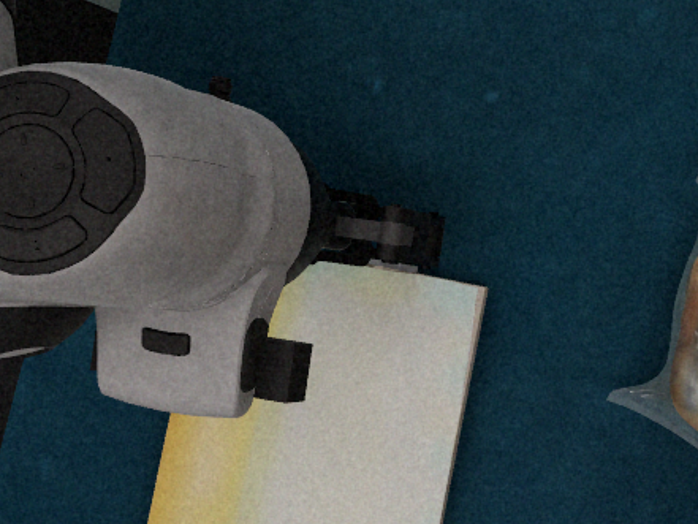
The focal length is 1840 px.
How far does the surface at (x=364, y=434) lie from the point of view of this shot?
A) 0.24 metres
B) 0.92 metres
C) 0.47 metres
D) 0.13 metres
B
At what distance from the camera does the surface at (x=124, y=182) appear?
A) 0.62 metres
B) 4.36 metres
C) 1.19 metres
D) 2.27 metres
A
Estimate depth: the surface at (x=333, y=491).
A) 0.93 metres
B) 0.44 metres
C) 1.96 metres
A
Which is closer to the camera if you compare the surface at (x=360, y=445) and the surface at (x=113, y=287)?
A) the surface at (x=360, y=445)
B) the surface at (x=113, y=287)
B
How far from the surface at (x=124, y=182) is the surface at (x=364, y=434)?
A) 0.17 metres
B) 1.32 metres
C) 0.66 metres
D) 0.34 metres
D
